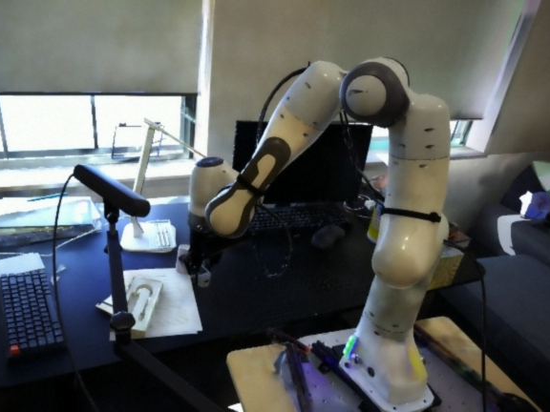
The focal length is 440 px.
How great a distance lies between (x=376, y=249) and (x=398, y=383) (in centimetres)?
31.4

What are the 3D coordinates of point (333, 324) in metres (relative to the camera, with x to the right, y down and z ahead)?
(0.231, 0.471, 1.748)

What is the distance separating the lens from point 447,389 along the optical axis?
42.10 inches

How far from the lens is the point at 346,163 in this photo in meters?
1.682

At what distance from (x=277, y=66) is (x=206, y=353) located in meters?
1.332

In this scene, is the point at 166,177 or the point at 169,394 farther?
the point at 166,177

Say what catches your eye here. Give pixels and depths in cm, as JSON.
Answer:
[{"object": "folder", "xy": [9, 213], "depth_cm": 138.7}, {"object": "small keyboard", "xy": [39, 330], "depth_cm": 101.6}, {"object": "white desk lamp", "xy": [152, 127], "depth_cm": 129.8}]

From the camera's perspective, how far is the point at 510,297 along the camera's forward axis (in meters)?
1.994

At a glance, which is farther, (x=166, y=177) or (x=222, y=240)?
(x=166, y=177)

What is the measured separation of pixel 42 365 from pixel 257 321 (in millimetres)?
539

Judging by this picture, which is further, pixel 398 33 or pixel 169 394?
pixel 398 33

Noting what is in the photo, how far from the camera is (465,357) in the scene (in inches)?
46.85

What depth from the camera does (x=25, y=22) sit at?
1.427 m

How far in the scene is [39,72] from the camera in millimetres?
1514

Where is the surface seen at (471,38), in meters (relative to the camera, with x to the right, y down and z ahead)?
(0.997, -0.855, 2.295)

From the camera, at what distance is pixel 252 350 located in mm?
1095

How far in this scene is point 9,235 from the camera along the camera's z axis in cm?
133.7

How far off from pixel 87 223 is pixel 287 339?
784 millimetres
